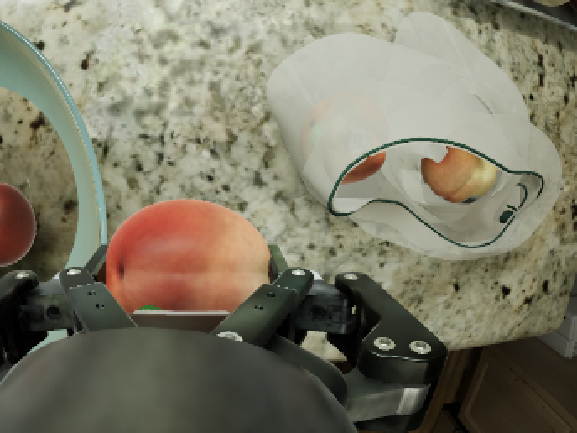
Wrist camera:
whats closer to the camera the spot at (x=505, y=417) or the white bag seen at (x=353, y=96)
Answer:
the white bag seen at (x=353, y=96)
Which one is more in the foreground, the spot at (x=161, y=27) or the spot at (x=470, y=393)?
Answer:
the spot at (x=161, y=27)
Report the depth value at the spot at (x=155, y=381). No need to be exact.
Answer:
0.04 m
